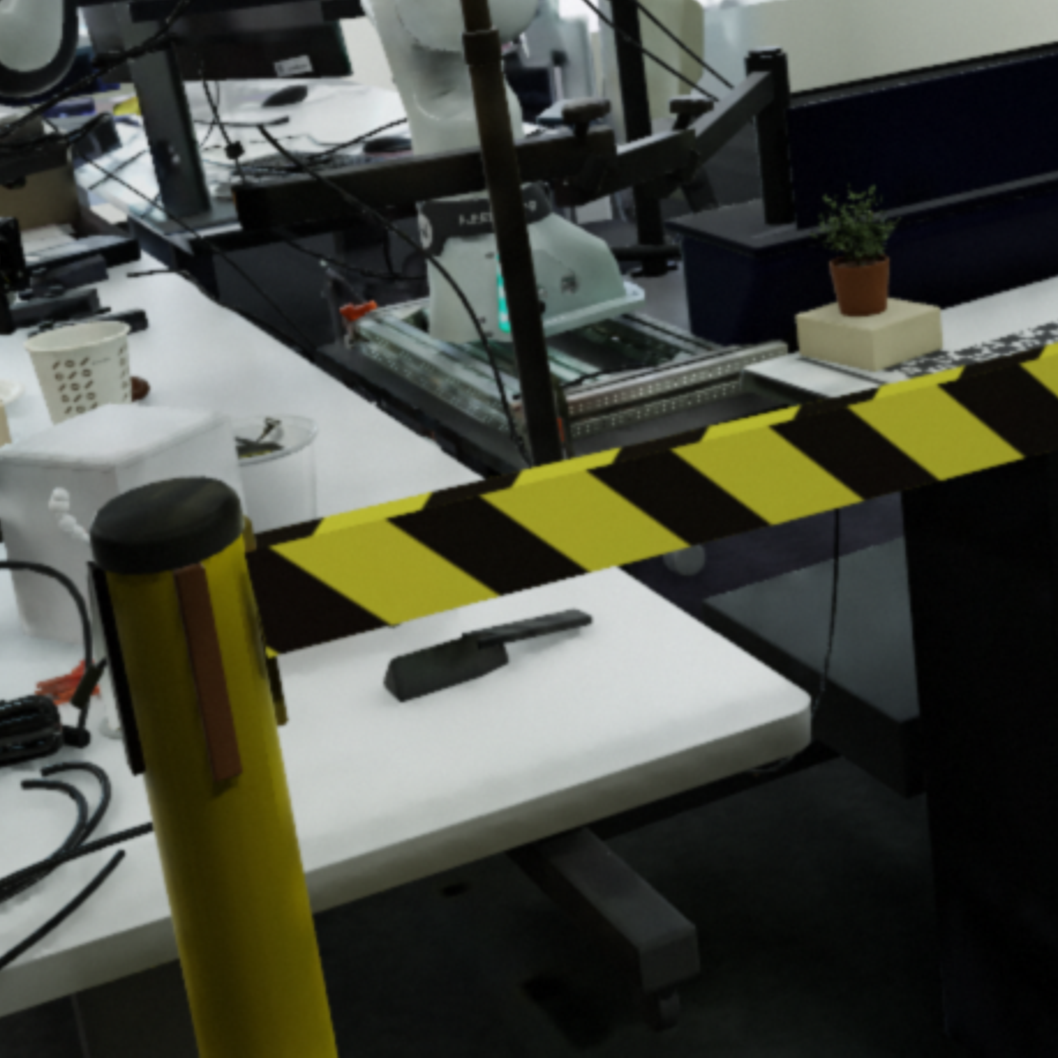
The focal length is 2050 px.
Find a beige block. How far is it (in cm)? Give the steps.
Position in the image: (853, 336)
Endpoints: (799, 341), (942, 329)
Size in pixels = sqrt((942 - 799)**2 + (341 - 329)**2) = 144 px
Real size ~ 12.9 cm
Depth = focal length * real size / size in pixels = 2050 * 12.9 / 144 = 183.6 cm
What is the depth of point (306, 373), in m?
2.038
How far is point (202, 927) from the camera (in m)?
0.887
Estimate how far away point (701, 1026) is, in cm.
222.9
